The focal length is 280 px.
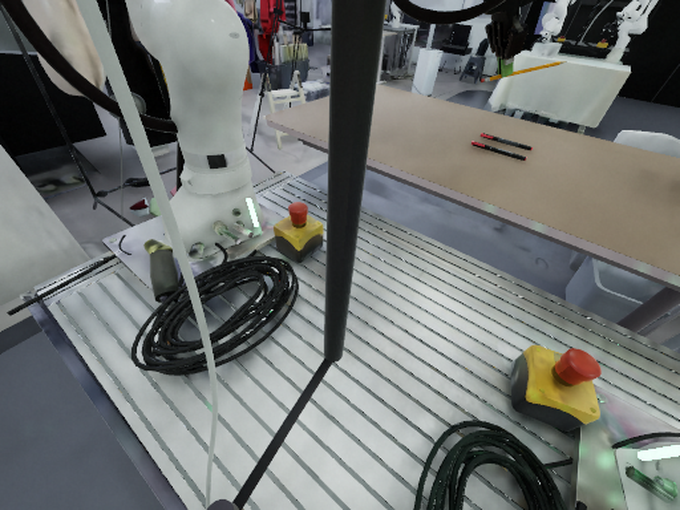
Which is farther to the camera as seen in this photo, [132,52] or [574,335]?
[132,52]

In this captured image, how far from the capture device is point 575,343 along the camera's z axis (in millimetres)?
474

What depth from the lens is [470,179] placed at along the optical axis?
0.593 meters

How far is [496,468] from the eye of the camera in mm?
341

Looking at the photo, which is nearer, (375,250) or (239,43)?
(239,43)

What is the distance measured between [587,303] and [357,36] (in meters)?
1.696

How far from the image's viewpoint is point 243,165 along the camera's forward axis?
531 mm

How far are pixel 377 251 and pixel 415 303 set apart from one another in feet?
0.483

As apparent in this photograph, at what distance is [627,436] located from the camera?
354mm

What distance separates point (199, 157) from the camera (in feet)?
1.573

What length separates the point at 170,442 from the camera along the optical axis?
0.340m

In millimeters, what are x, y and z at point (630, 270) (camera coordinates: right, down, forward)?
(519, 27, 500)

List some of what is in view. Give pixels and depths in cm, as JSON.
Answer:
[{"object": "emergency stop button", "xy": [561, 389], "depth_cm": 35.3}]

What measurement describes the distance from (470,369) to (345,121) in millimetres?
432

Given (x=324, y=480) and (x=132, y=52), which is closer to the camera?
(x=324, y=480)

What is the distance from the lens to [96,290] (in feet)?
1.626

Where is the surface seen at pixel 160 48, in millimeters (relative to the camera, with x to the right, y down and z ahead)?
(-224, -258, 349)

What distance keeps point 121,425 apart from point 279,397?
199mm
